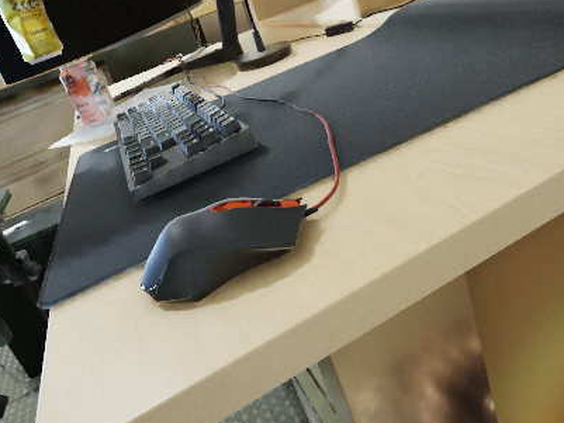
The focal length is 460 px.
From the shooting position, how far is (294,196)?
372 millimetres

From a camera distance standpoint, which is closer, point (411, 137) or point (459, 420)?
point (459, 420)

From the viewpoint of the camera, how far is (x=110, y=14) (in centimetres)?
95.2

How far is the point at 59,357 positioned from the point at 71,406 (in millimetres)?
47

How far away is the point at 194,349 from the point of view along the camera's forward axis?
0.262 metres

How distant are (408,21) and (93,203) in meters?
0.542

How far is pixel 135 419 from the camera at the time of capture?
0.235 meters

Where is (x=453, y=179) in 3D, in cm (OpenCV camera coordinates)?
(11.7, -2.5, 32.2)

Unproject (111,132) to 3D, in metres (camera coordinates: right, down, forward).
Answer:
(-0.285, -0.135, 0.746)

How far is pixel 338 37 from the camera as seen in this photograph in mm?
855

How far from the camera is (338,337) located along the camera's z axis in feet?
0.879

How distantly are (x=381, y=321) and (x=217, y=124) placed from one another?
0.938 feet

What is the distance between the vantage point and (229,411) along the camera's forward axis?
256 millimetres

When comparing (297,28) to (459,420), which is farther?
(297,28)

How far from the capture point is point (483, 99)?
40.7 centimetres

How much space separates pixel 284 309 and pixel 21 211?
2.122 metres
